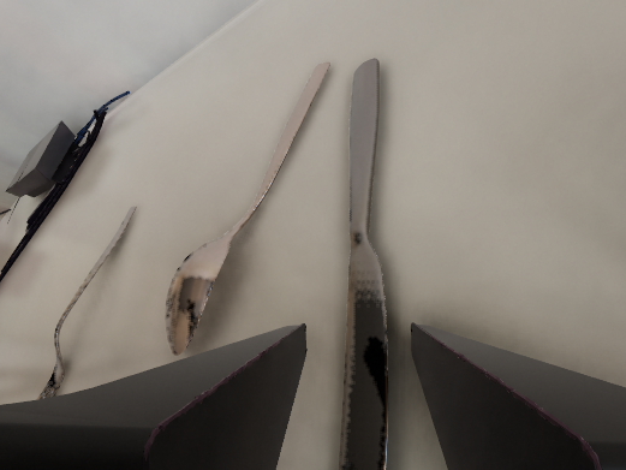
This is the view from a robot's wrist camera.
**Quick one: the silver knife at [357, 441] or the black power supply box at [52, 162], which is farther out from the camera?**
black power supply box

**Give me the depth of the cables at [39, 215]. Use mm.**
597

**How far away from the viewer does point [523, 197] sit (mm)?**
102

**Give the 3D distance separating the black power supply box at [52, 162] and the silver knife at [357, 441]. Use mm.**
752

